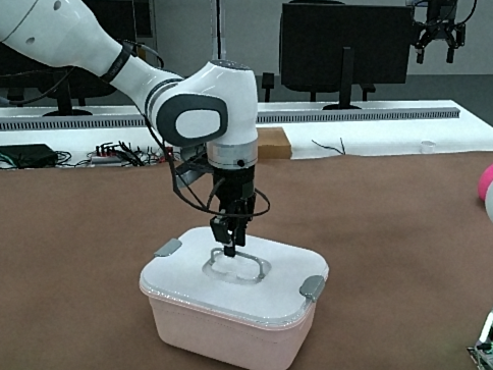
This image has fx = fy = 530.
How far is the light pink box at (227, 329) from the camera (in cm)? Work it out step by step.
True size ≈ 28.8 cm
Endpoints: (155, 320), (304, 339)
Size in the image = √((304 − 155)² + (339 − 320)²) = 150 px
Distance from the camera = focal length × true size ÷ size in the image = 530 × 28.8 ÷ 150 = 101.8 cm
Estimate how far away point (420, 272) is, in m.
1.32
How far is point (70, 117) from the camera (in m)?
2.11
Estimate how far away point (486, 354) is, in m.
1.04
